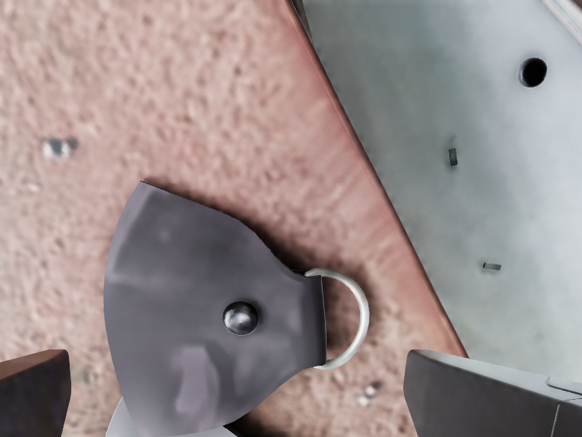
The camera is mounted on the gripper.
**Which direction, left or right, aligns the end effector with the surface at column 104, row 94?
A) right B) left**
B) left

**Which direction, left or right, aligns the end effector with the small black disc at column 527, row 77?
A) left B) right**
B) right

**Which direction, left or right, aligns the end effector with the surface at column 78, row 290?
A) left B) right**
A) left

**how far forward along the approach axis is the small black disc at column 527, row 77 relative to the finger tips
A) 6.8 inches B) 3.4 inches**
B) 3.4 inches

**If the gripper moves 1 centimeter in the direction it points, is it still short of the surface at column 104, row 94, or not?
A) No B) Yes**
B) Yes

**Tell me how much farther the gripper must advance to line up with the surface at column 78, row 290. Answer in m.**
0.025 meters

